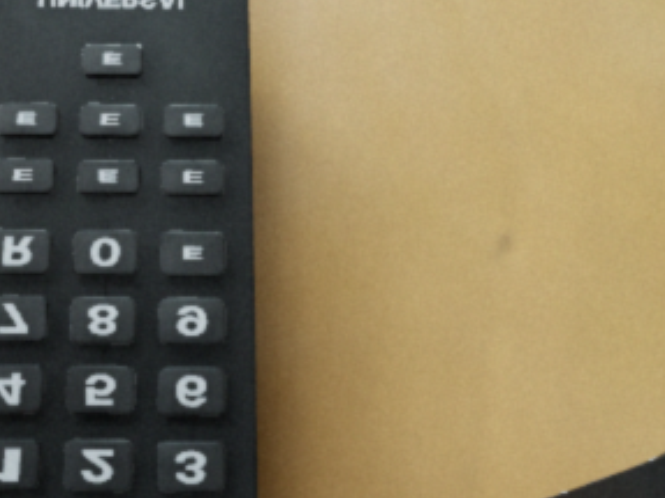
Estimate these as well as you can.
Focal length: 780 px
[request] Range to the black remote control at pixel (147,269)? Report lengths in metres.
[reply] about 0.12 m
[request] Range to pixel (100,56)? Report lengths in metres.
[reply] about 0.12 m
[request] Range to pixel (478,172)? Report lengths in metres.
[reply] about 0.16 m
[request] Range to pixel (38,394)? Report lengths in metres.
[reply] about 0.12 m
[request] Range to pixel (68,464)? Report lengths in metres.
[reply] about 0.12 m
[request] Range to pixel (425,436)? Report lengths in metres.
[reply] about 0.15 m
